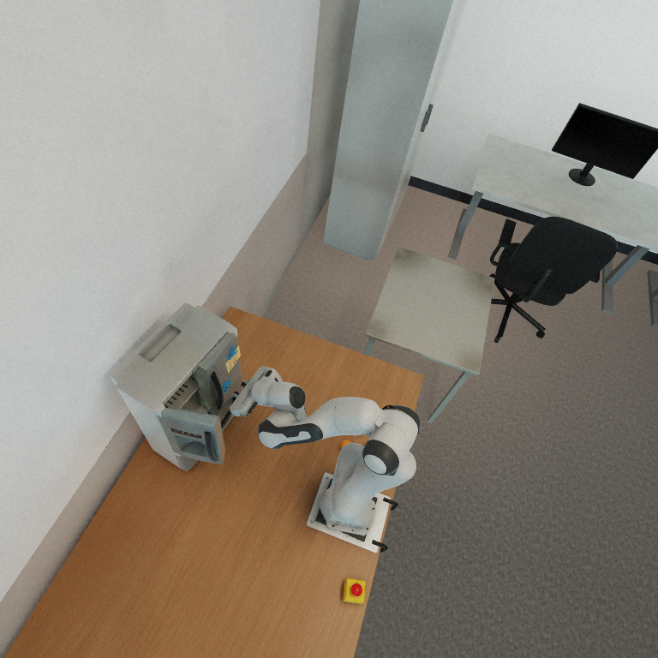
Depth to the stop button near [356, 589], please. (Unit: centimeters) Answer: Measured from the camera, the stop button near [356, 589] is 154 centimetres away.
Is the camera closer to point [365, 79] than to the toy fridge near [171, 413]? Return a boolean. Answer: false
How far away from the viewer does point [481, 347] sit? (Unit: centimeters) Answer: The image puts point [481, 347] at a depth of 233 centimetres.
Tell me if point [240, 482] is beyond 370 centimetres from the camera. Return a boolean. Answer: false
